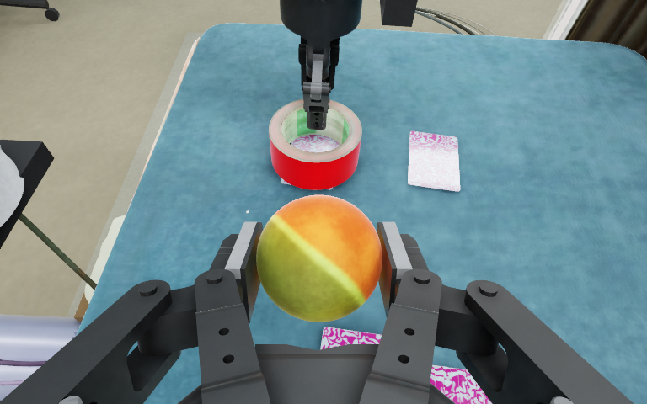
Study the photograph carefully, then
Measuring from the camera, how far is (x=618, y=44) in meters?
0.699

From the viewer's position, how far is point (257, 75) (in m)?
0.568

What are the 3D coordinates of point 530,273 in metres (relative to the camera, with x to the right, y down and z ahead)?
(0.200, 0.069, 0.396)

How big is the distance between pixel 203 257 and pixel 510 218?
31.9cm

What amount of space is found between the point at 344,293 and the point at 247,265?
0.034 metres

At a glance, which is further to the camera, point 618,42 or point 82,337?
point 618,42

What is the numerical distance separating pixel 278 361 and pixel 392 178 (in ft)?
1.256

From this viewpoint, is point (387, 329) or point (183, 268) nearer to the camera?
point (387, 329)

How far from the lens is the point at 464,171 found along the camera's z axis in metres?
0.473

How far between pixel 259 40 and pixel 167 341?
577 mm

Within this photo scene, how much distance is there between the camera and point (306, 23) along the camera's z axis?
351mm

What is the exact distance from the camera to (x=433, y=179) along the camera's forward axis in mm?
459

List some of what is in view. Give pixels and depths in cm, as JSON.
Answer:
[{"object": "red tape roll", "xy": [310, 172], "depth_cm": 42.2}]

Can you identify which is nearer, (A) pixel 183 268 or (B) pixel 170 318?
(B) pixel 170 318

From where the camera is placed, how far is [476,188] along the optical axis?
1.502ft

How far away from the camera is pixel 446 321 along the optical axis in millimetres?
121

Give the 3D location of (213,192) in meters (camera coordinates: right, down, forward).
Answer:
(-0.119, -0.010, 0.442)

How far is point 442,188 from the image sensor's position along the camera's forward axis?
452 mm
